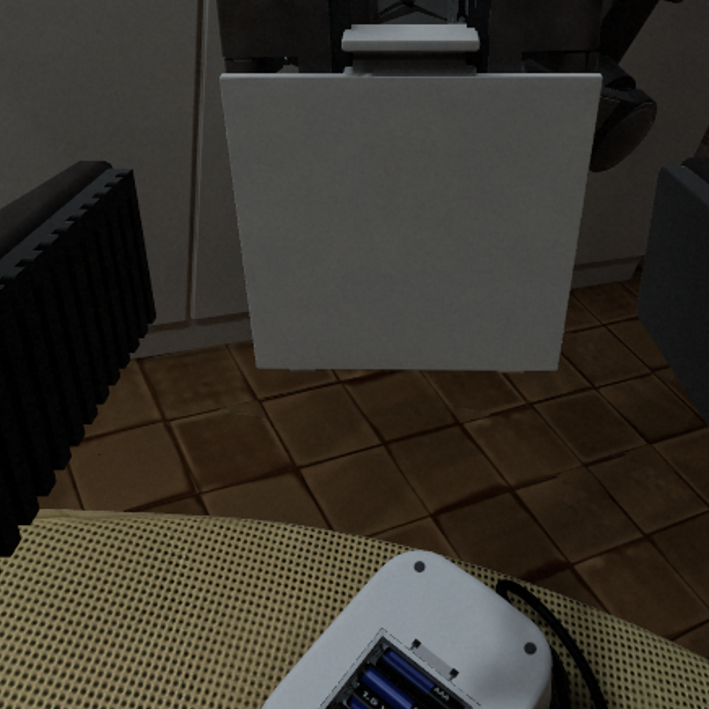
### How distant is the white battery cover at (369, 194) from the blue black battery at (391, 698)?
28.4 cm.

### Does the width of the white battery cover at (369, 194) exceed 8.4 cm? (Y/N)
N.

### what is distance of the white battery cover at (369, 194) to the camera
12.5 cm.

